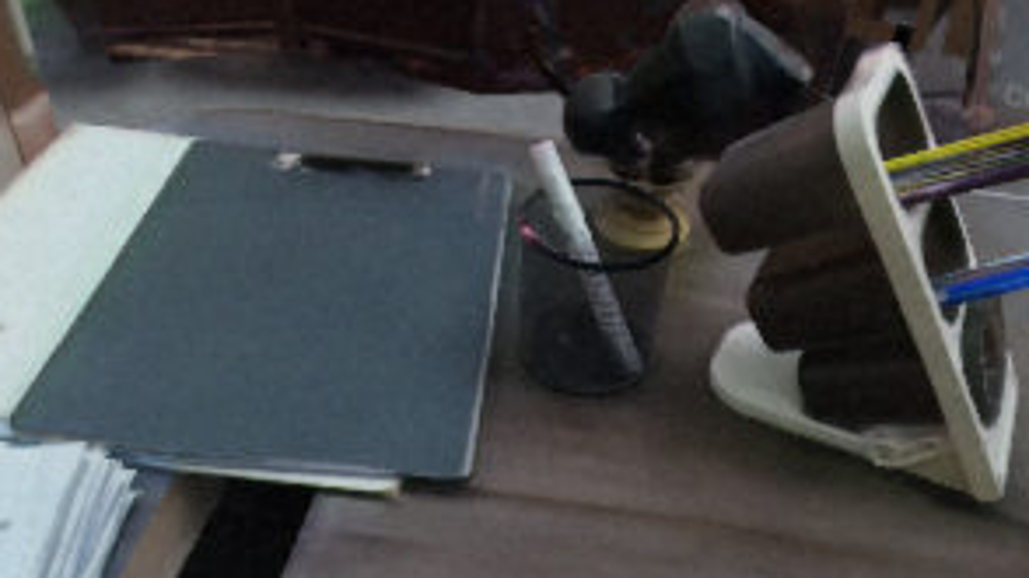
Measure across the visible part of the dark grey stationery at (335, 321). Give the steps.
Actual size ≈ 24.0 cm
Endpoints: (91, 295), (492, 338)
Size in pixels = sqrt((492 - 91)^2 + (338 - 295)^2) = 403 px
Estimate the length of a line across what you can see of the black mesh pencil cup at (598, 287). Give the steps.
Actual size ≈ 13.1 cm
Endpoints: (595, 398), (601, 178)
Size in pixels = sqrt((601 - 595)^2 + (398 - 178)^2) = 220 px
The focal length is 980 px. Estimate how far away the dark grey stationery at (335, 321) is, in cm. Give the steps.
Depth = focal length * actual size / size in pixels = 980 * 24.0 / 403 = 58.4 cm
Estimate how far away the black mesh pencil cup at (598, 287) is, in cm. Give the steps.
Depth = focal length * actual size / size in pixels = 980 * 13.1 / 220 = 58.4 cm
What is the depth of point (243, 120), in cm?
77.2
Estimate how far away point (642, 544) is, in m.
0.495
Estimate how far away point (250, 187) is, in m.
0.686
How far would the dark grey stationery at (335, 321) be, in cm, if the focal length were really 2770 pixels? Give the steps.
Depth = focal length * actual size / size in pixels = 2770 * 24.0 / 403 = 165.0 cm
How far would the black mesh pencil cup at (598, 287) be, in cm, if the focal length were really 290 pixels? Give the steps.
Depth = focal length * actual size / size in pixels = 290 * 13.1 / 220 = 17.3 cm
